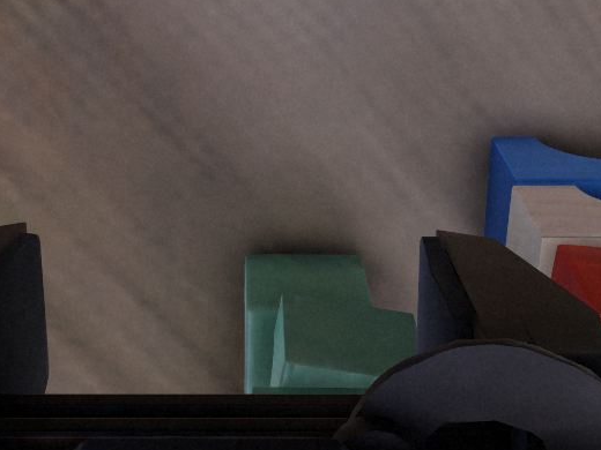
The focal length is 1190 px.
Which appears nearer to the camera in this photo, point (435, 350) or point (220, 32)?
point (435, 350)

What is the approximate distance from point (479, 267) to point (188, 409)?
0.043 meters

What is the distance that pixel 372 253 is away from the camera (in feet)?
0.967

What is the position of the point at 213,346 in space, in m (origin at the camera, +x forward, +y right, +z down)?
(0.303, -0.022, 0.031)

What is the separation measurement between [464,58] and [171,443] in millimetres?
184

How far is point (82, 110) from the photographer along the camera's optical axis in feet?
0.908

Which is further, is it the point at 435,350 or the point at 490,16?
the point at 490,16

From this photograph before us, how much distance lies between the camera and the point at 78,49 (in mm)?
271

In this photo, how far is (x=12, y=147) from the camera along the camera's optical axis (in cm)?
28.0

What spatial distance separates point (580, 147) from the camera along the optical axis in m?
0.286

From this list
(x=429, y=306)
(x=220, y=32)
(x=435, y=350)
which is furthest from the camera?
(x=220, y=32)

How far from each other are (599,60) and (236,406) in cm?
17.4

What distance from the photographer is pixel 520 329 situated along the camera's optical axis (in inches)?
5.06

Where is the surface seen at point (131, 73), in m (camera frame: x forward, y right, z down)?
(0.274, -0.039, -0.035)

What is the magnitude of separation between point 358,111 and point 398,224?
1.21 inches

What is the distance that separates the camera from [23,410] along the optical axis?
0.131 m

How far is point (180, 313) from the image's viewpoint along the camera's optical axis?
29.9cm

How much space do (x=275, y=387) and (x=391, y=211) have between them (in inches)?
2.74

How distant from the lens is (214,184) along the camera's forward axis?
0.937ft

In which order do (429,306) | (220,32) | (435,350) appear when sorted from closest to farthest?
(435,350)
(429,306)
(220,32)

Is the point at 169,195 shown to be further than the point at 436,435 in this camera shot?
Yes

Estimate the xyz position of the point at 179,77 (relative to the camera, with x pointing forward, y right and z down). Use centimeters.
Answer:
(27.5, -2.8, -3.4)

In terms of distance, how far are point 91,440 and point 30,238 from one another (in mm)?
56
